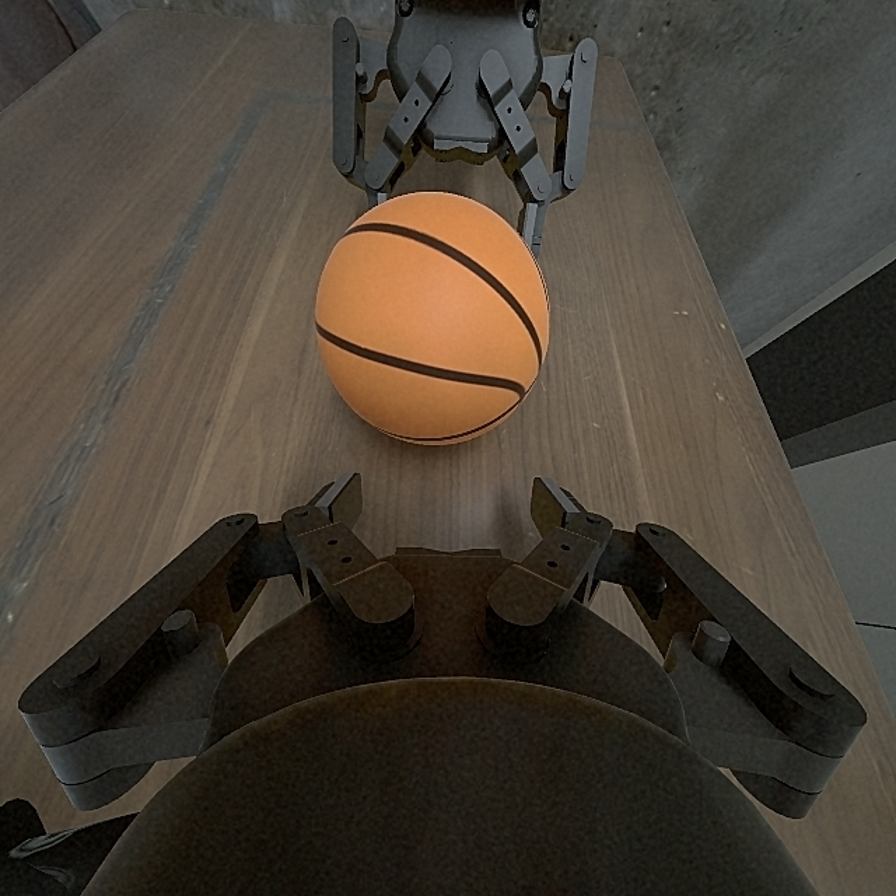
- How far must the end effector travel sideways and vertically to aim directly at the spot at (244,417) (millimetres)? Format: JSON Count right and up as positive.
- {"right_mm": -136, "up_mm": 26}
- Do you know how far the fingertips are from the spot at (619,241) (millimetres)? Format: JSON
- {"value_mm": 313}
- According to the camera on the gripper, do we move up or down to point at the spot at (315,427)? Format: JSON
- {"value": "up"}
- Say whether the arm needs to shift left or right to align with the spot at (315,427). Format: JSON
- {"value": "left"}
